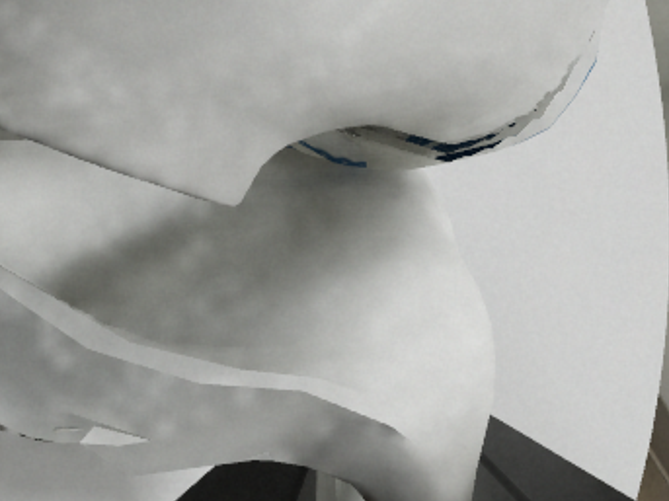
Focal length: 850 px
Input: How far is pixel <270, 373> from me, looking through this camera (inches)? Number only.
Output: 2.1
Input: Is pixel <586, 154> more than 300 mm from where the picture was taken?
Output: Yes
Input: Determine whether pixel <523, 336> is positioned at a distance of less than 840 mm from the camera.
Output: Yes
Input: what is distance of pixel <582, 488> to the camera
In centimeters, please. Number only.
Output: 7.8
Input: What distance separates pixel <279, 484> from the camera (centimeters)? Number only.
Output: 7.8
